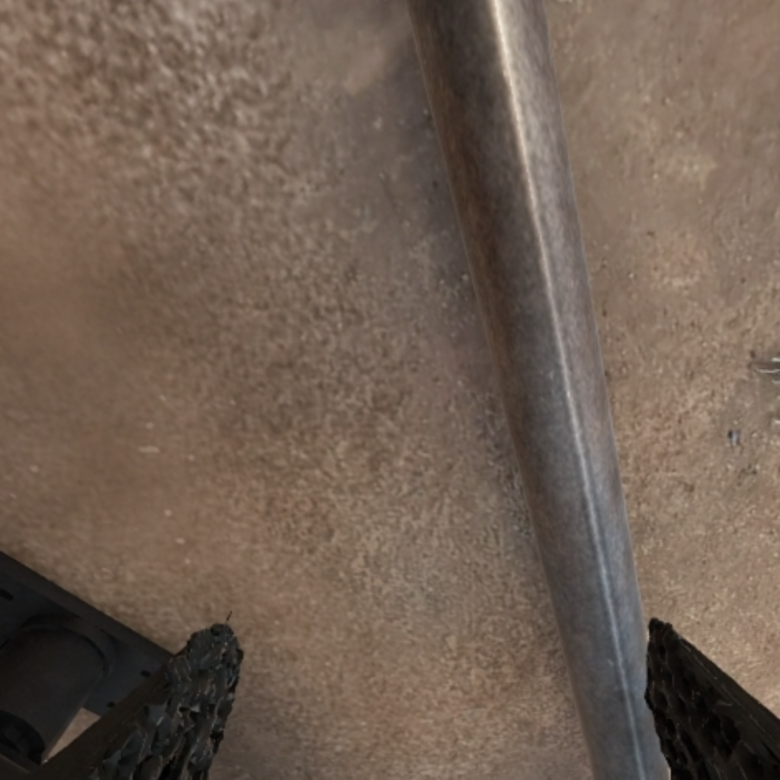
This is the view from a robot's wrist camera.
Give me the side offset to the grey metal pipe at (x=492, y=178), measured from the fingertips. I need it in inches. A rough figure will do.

Around 1 in right.

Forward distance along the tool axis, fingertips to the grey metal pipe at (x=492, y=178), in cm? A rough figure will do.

The grey metal pipe at (x=492, y=178): 14 cm.

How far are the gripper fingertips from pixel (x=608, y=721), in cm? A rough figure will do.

Around 27 cm to pixel (x=608, y=721).

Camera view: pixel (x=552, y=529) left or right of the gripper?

Right for pixel (x=552, y=529).

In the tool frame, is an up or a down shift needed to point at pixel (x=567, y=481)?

Shift down.

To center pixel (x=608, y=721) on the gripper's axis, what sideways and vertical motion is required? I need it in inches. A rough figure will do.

Go 4 in right and 9 in down.

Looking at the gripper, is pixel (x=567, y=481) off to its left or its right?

Easy: right.

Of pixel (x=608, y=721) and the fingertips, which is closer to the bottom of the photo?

Pixel (x=608, y=721) is nearer the bottom of the photo than the fingertips.

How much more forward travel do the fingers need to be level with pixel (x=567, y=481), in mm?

I'd say 124 mm.

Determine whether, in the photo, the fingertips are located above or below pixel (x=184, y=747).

In the photo, the fingertips are above pixel (x=184, y=747).

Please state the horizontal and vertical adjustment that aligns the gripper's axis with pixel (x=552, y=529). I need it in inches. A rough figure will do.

The gripper should go 2 in right and 3 in down.

